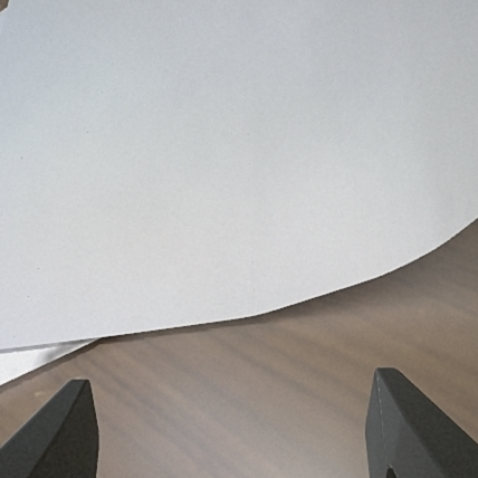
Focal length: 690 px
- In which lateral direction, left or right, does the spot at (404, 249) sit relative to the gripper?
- right
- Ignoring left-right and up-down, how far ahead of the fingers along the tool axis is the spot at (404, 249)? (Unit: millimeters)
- 74 mm
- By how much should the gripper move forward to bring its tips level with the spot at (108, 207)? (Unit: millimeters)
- 166 mm
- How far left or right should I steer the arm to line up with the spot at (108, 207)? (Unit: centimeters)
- 4.8 cm to the left
